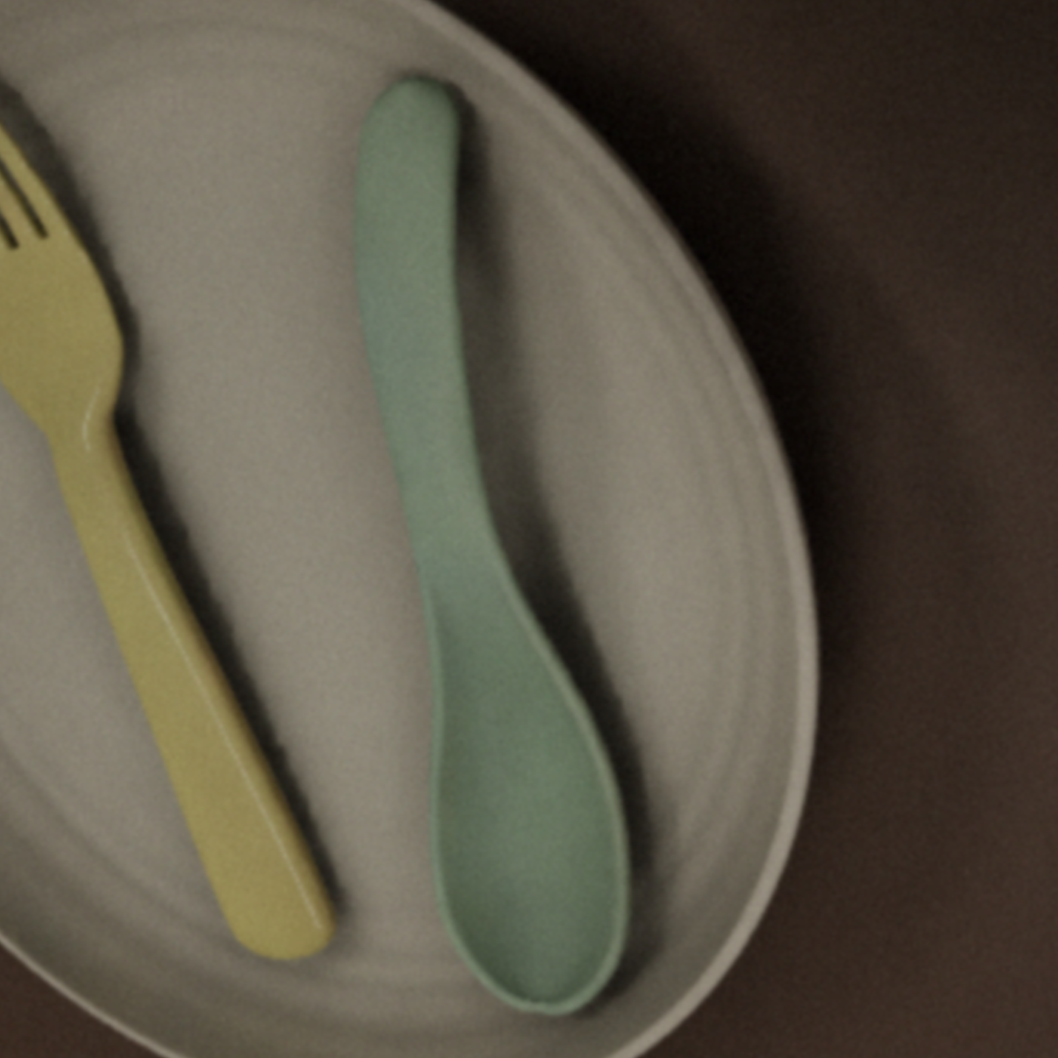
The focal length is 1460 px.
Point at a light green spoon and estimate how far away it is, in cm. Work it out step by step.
Location: (525, 942)
Endpoints: (430, 77), (550, 1014)
Size in pixels = √((550 - 430)² + (1014 - 77)²) = 945 px
Real size ≈ 14.7 cm
Depth = focal length · real size / size in pixels = 1460 · 14.7 / 945 = 22.7 cm
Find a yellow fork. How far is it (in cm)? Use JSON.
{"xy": [229, 797], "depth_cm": 26.1}
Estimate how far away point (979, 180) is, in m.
0.19
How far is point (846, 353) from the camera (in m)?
0.20
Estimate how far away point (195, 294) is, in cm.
23.4
